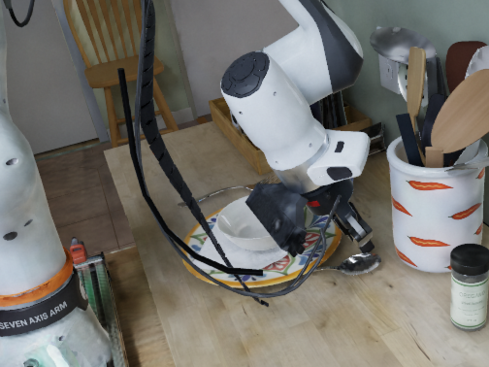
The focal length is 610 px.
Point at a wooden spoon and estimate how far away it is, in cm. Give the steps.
Pixel: (463, 112)
Opposite edges: (445, 102), (481, 138)
Size in the image = √((481 − 445)² + (138 − 102)²) = 51 px
Actual size ≈ 6.5 cm
Distance from the camera = focal length × actual size ÷ size in the image = 610 × 6.5 ÷ 51 = 77.7 cm
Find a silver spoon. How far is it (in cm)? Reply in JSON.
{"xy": [365, 262], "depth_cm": 94.0}
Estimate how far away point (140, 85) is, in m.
0.668
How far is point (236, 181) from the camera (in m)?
1.239
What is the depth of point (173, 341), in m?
0.852
